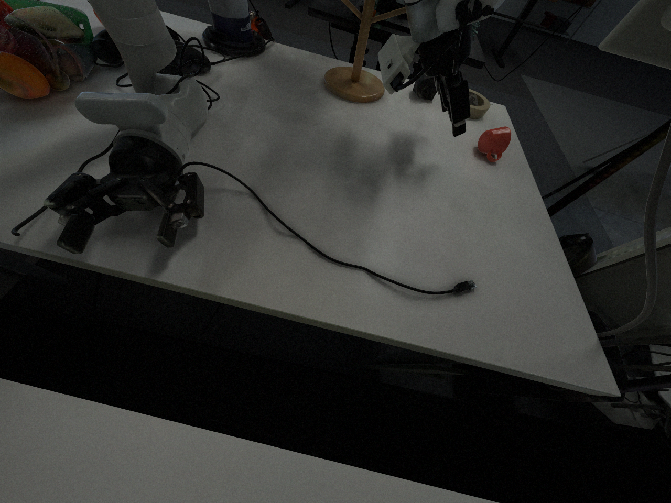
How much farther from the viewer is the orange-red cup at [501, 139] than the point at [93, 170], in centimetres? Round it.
About 14 cm

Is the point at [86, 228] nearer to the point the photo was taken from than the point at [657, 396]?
Yes

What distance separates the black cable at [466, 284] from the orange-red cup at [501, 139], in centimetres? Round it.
About 37 cm

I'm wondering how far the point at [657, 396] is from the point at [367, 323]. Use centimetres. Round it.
About 154 cm

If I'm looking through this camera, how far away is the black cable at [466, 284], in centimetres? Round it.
About 31 cm

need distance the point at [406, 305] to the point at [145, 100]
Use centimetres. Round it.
About 41 cm

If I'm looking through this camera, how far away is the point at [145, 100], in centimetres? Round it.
About 25 cm

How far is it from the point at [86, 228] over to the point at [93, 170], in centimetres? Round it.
About 15 cm

